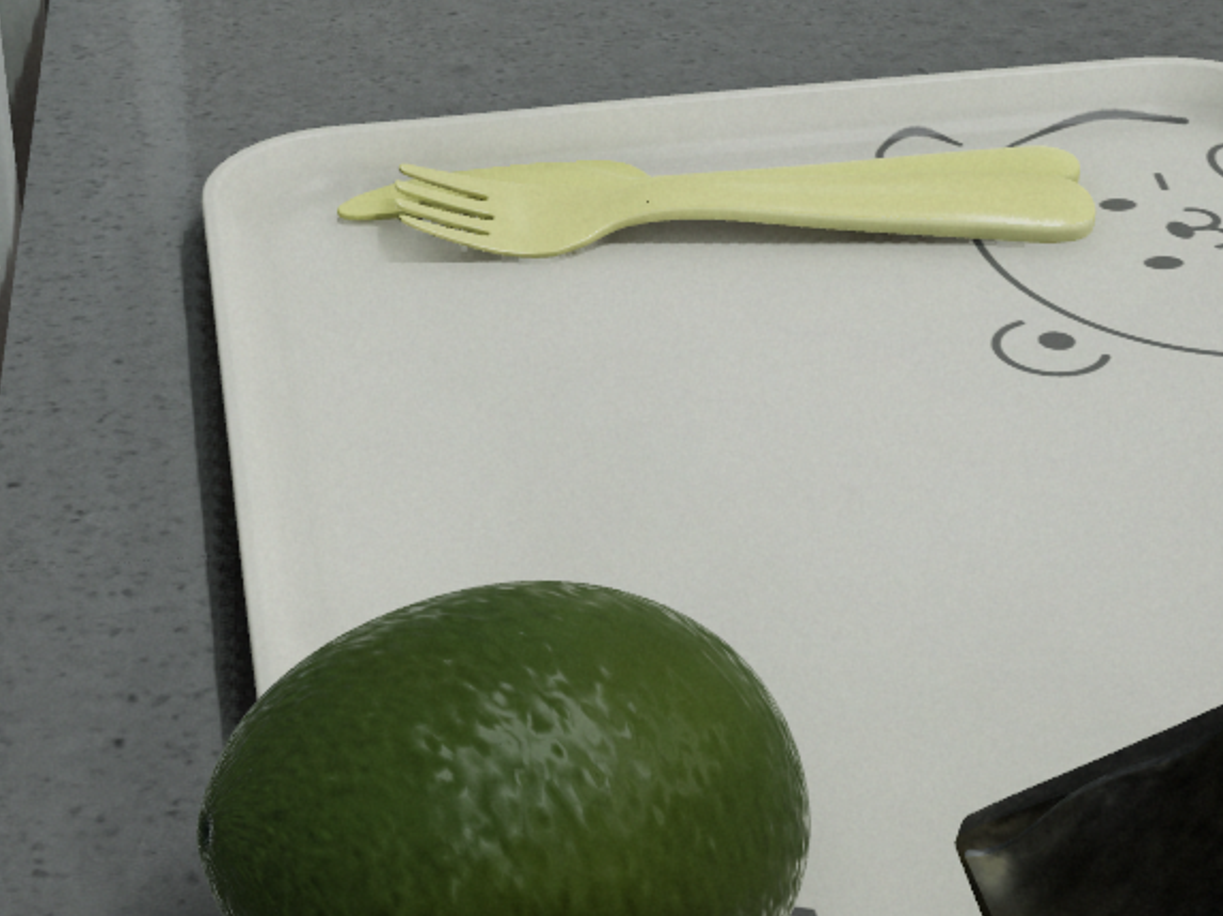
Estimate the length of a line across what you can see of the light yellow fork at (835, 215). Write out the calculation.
Actual size ~ 15.1 cm
Endpoints: (401, 210), (1094, 218)
Size in the image = sqrt((1094 - 401)**2 + (218 - 210)**2) = 693 px
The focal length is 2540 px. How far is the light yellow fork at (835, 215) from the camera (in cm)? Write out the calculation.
Depth = focal length * actual size / size in the image = 2540 * 15.1 / 693 = 55.3 cm
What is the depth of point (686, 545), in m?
0.464
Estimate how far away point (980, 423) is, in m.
0.496
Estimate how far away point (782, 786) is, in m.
0.337
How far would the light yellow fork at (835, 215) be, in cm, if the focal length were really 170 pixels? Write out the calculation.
Depth = focal length * actual size / size in the image = 170 * 15.1 / 693 = 3.7 cm
